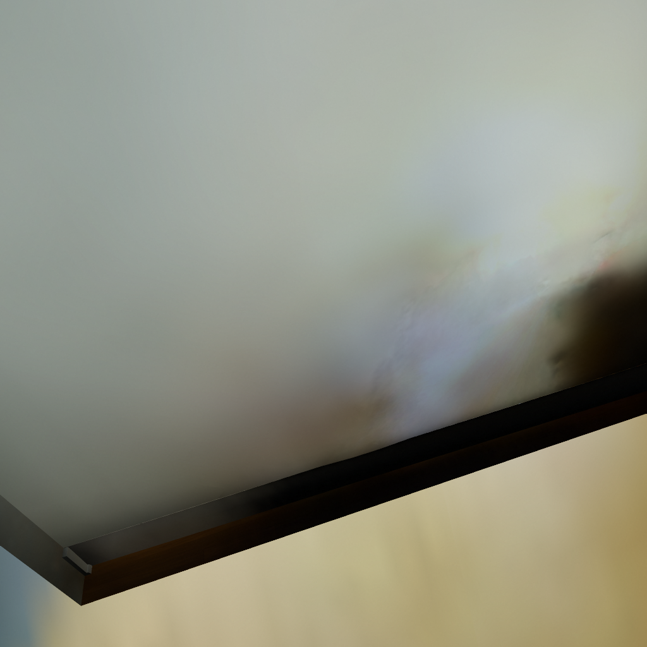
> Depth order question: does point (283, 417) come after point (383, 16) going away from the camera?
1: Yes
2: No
1
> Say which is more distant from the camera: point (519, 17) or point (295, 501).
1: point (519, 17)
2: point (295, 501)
2
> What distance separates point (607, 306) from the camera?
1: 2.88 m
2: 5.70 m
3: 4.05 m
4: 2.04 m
4
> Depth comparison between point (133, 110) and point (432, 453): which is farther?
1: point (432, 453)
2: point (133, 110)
1
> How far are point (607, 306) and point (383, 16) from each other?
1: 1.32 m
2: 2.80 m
1
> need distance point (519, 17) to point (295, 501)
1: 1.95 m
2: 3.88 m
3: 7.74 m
1
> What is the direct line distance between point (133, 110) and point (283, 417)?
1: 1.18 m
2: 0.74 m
1
